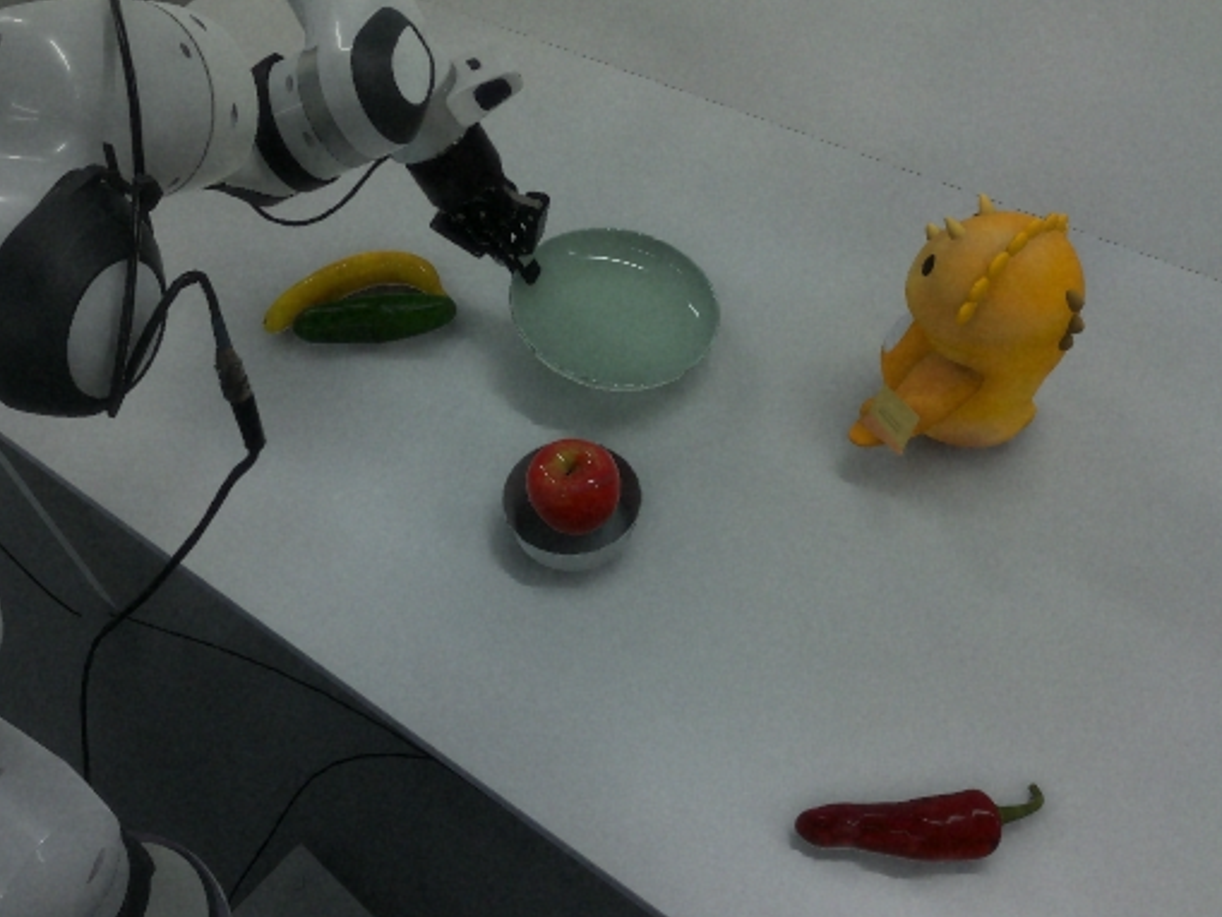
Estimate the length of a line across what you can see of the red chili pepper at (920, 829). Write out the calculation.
Real span ≈ 4.5 cm
Edges: (917, 796), (924, 861)
Apparent span = √((924 - 917)² + (861 - 796)²) = 65 px
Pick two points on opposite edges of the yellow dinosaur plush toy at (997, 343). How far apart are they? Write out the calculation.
Real span ≈ 12.3 cm
Edges: (907, 310), (1056, 365)
Apparent span = √((1056 - 907)² + (365 - 310)²) = 159 px
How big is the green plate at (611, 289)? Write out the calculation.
Real span ≈ 19.6 cm
Edges: (511, 309), (719, 309)
Apparent span = 719 - 511 = 208 px
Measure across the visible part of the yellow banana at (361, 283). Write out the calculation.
Real span ≈ 16.9 cm
Edges: (274, 302), (434, 268)
Apparent span = √((434 - 274)² + (302 - 268)²) = 164 px
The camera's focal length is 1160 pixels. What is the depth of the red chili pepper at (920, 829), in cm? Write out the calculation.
Depth = focal length × real span / apparent span = 1160 × 4.5 / 65 = 80.3 cm
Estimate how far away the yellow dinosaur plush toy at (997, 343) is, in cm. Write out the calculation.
Depth = focal length × real span / apparent span = 1160 × 12.3 / 159 = 89.7 cm
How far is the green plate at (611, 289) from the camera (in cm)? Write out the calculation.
Depth = focal length × real span / apparent span = 1160 × 19.6 / 208 = 109.3 cm
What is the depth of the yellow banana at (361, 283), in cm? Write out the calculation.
Depth = focal length × real span / apparent span = 1160 × 16.9 / 164 = 119.5 cm
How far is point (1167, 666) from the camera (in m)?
0.88
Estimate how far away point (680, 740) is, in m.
0.89
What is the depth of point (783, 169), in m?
1.26
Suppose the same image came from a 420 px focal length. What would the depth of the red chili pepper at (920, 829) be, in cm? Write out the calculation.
Depth = focal length × real span / apparent span = 420 × 4.5 / 65 = 29.1 cm
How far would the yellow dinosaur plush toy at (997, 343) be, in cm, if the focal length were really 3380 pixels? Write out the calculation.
Depth = focal length × real span / apparent span = 3380 × 12.3 / 159 = 261.5 cm
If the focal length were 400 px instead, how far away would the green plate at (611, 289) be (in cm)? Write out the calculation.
Depth = focal length × real span / apparent span = 400 × 19.6 / 208 = 37.7 cm
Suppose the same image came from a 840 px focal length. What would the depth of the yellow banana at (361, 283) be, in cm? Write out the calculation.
Depth = focal length × real span / apparent span = 840 × 16.9 / 164 = 86.6 cm
